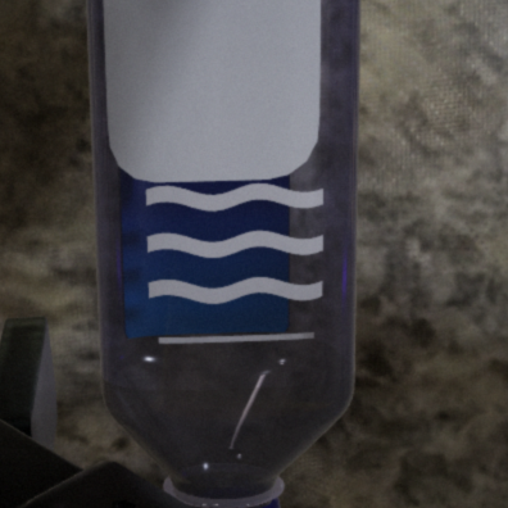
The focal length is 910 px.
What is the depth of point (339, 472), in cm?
27.2
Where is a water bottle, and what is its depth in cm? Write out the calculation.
Position in the image: (235, 154)
Endpoints: (93, 181), (357, 181)
Size in pixels = 357 − 93 = 264 px
Real size ≈ 5.8 cm
Distance = focal length × real size / size in pixels = 910 × 5.8 / 264 = 20.0 cm
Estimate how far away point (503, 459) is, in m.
0.274
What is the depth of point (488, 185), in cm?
25.7
